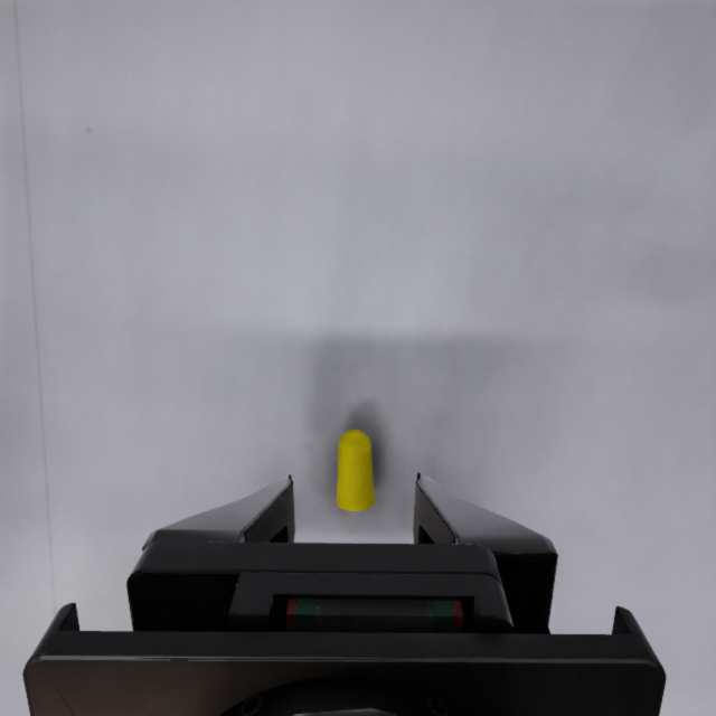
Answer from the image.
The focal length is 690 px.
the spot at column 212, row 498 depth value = 23.0cm
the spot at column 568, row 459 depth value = 22.5cm
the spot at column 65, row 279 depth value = 21.0cm
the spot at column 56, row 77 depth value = 19.4cm
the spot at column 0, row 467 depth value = 22.8cm
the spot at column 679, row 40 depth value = 19.0cm
